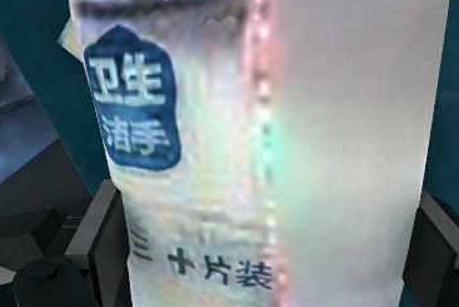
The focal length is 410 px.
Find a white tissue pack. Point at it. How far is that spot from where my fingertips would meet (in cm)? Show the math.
Where the fingertips would meet: pixel (257, 200), depth ≈ 13.0 cm
White tissue pack: pixel (302, 196), depth ≈ 9.5 cm
Ahead = object depth - fingertip depth = 9.5 - 13.0 = -3.5 cm
Right of the fingertips ≈ 0.8 cm
Down from the fingertips ≈ -0.5 cm
Distance = sqrt(ahead^2 + right^2 + down^2) = sqrt((-3.5)^2 + 0.8^2 + (-0.5)^2) = 3.6 cm
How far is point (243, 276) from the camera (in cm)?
10.9
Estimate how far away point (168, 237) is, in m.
0.111
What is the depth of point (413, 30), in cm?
8.2
